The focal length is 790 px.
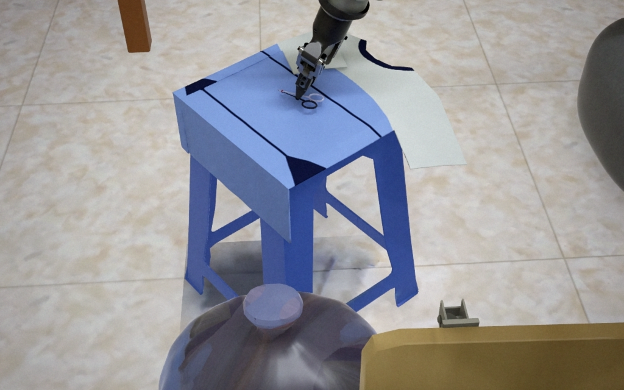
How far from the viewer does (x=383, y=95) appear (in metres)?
1.24

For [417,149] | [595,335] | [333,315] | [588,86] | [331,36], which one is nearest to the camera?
[595,335]

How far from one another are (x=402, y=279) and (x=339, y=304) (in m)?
0.51

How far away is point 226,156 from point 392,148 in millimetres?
266

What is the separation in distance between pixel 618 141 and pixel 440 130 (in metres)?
0.59

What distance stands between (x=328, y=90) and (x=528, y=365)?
67.9 cm

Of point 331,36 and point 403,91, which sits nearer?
point 331,36

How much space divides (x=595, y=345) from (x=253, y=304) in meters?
0.37

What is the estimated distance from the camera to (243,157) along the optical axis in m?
1.15

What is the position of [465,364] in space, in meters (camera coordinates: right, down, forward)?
(0.127, 0.140, 0.653)

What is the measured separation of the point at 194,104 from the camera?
1.23 metres

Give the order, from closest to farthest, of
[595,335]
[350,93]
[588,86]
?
[595,335]
[350,93]
[588,86]

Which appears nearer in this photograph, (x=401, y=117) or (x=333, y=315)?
(x=333, y=315)

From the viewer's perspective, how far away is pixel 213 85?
1261 millimetres

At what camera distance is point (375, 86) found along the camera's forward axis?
49.43 inches

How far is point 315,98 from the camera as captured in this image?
123.1 cm

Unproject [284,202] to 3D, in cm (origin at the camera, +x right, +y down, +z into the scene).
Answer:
(-3.8, 1.1, 111.1)

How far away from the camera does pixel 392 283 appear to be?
1441mm

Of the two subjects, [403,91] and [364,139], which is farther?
[403,91]

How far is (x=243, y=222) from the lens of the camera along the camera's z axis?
5.106 ft

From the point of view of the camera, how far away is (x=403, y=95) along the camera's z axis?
4.063 ft

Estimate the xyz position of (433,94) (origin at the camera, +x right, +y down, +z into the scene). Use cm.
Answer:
(19.1, -15.8, 124.6)

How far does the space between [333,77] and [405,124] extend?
0.517ft
